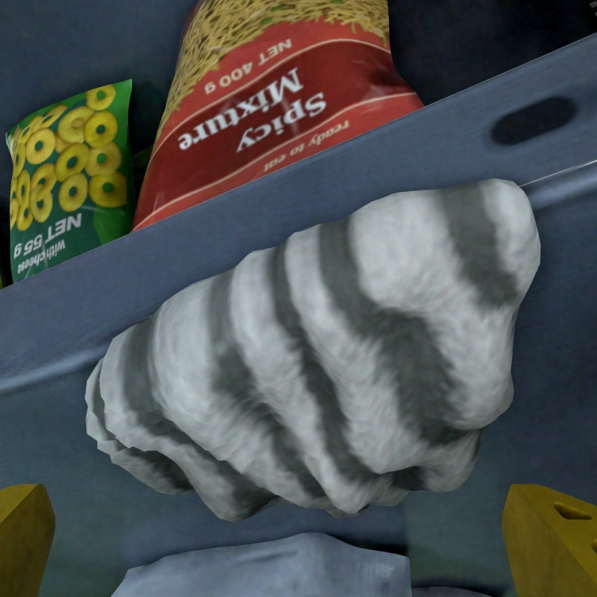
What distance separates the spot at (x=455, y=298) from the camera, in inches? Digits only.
3.7
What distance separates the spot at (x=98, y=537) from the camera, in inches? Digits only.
9.3
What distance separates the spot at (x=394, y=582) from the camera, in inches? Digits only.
8.9
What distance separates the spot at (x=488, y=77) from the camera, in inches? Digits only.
19.7
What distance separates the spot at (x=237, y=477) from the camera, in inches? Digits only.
4.7
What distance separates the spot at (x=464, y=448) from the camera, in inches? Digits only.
4.9
